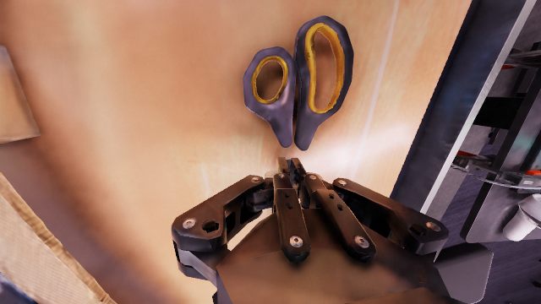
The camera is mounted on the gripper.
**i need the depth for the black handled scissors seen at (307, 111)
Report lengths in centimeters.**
13.8 centimeters.

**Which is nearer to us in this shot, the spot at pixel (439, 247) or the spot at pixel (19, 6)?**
The spot at pixel (439, 247).

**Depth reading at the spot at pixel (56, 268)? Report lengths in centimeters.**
13.0 centimeters.

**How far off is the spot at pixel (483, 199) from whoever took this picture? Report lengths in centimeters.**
37.9 centimeters.

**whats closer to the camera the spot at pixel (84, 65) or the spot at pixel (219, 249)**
The spot at pixel (219, 249).

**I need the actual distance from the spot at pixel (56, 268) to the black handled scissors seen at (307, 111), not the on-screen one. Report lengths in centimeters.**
23.2 centimeters.

